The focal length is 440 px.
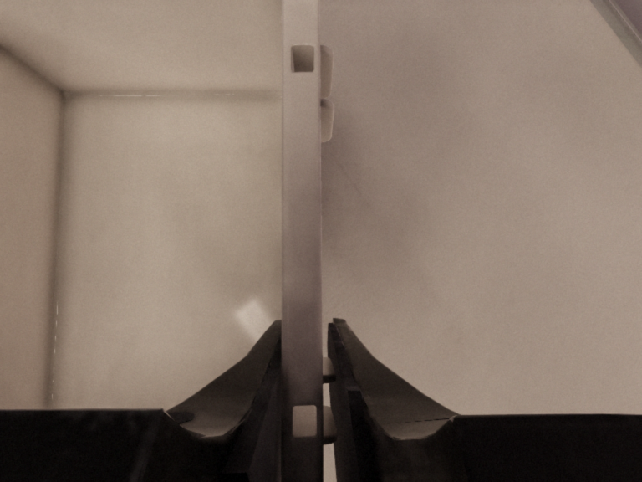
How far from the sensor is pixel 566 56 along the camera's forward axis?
1.224 feet

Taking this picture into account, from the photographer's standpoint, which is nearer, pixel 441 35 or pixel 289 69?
pixel 289 69

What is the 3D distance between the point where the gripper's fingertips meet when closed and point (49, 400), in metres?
0.117

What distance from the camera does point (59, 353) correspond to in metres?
0.178

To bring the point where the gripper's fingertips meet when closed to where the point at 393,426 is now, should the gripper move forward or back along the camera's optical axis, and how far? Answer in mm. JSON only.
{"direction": "back", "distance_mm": 76}

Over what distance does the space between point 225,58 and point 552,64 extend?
0.326 metres

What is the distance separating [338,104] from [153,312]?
25.4 cm

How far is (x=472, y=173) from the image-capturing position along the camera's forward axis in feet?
1.209

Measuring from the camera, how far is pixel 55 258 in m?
0.181

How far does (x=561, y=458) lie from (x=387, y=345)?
1.107ft

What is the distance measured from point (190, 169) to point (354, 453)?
14.1cm

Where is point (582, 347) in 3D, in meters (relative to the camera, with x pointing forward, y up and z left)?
(0.362, -0.088, -0.215)

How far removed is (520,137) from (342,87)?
15.6cm

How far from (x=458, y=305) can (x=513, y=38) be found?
23.2cm

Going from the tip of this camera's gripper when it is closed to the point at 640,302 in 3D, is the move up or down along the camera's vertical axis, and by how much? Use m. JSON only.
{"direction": "down", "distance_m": 0.027}

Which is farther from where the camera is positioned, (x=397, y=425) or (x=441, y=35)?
(x=441, y=35)

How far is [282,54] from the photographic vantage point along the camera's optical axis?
4.39 inches

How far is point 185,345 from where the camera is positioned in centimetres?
17.9

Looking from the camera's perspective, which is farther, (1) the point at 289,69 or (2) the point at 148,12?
(2) the point at 148,12

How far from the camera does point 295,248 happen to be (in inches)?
4.20

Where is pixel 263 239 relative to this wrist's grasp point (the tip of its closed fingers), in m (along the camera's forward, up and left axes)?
(0.039, 0.025, 0.020)

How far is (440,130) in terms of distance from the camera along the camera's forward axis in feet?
1.215

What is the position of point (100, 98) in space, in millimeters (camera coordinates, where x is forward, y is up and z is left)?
(188, 61, 94)

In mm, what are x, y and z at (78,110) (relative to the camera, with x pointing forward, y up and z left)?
(187, 56, 103)

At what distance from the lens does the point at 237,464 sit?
0.197 feet

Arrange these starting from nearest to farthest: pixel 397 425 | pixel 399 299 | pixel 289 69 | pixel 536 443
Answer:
pixel 536 443 < pixel 397 425 < pixel 289 69 < pixel 399 299

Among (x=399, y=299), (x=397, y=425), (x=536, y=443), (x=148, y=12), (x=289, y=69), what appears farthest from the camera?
(x=399, y=299)
